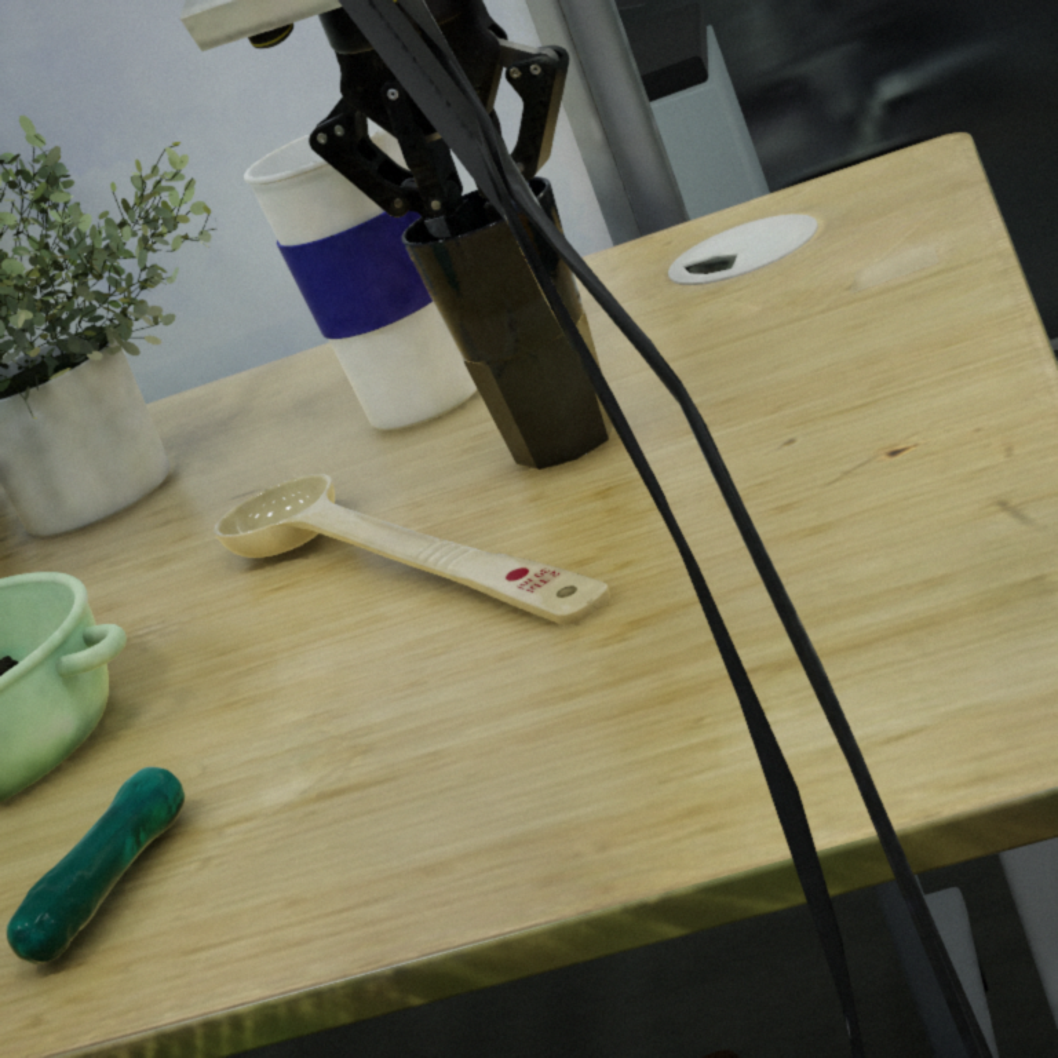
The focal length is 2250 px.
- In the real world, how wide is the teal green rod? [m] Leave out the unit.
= 0.021
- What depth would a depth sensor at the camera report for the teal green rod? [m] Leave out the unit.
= 0.858
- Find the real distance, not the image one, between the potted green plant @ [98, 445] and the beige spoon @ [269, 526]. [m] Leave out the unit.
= 0.213
